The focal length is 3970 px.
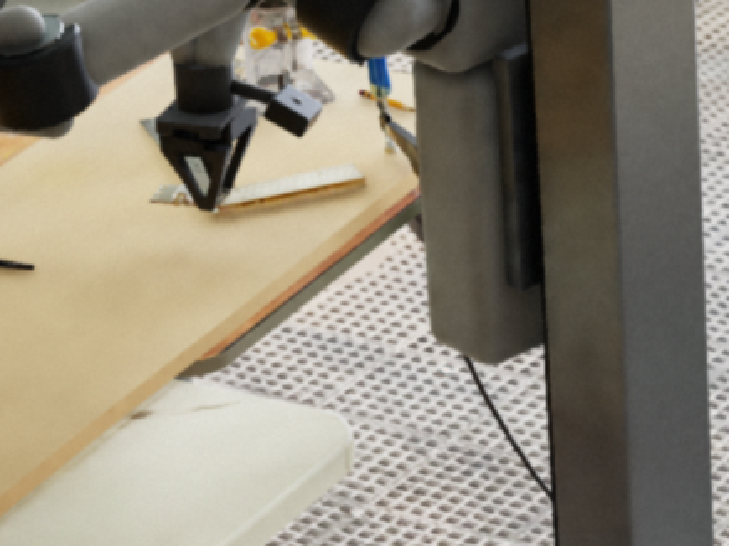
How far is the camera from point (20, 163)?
3.968m

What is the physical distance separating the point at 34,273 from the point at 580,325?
1.978 feet

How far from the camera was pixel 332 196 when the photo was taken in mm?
3847

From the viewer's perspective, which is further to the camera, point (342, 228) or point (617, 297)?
point (342, 228)

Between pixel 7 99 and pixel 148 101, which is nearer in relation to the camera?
pixel 7 99

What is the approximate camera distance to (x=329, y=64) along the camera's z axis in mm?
4139

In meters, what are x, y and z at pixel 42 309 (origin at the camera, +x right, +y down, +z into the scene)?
(-0.298, 0.033, 3.670)

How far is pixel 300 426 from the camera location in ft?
11.411

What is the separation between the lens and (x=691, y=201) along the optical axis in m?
3.364

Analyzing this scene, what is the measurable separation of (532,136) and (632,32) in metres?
0.167

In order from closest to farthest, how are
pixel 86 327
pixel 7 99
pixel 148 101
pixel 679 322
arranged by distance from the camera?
1. pixel 7 99
2. pixel 679 322
3. pixel 86 327
4. pixel 148 101

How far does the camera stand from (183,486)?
3395mm

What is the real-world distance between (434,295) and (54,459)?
366 millimetres

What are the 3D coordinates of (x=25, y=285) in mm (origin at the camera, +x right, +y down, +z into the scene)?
(-318, 12, 3717)

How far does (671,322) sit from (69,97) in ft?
1.865

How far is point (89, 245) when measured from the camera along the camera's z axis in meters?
3.786

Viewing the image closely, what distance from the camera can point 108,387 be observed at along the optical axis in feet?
11.549
